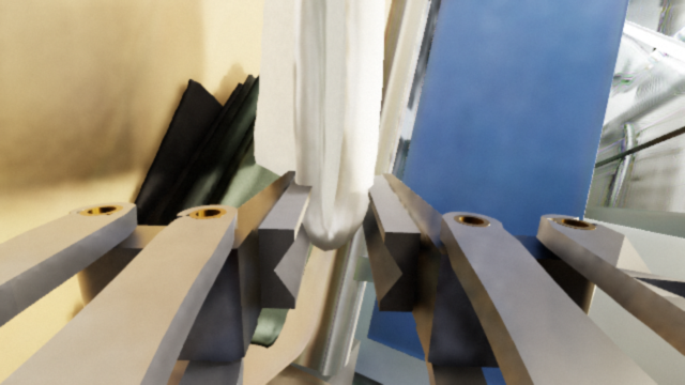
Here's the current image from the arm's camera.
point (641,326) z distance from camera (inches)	30.8
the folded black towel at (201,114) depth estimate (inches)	8.8
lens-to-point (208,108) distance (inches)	9.0
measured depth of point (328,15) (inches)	4.1
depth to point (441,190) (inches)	21.6
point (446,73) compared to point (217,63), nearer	point (217,63)
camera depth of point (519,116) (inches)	20.3
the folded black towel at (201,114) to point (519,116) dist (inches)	20.3
